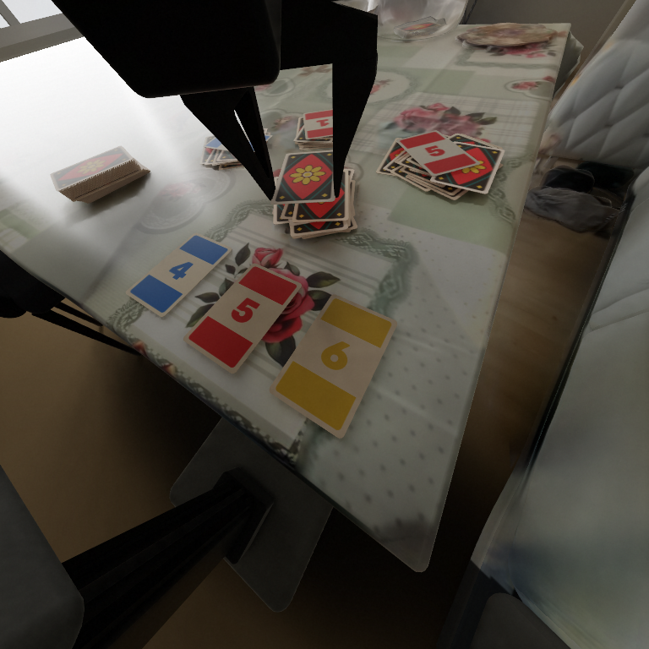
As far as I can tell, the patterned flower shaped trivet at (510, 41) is 15.0 in from the camera.
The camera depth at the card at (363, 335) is 5.5 in.
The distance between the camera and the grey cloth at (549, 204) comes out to 47.6 in.
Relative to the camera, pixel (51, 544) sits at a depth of 29.1 in.
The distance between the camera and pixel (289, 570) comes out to 20.8 in.
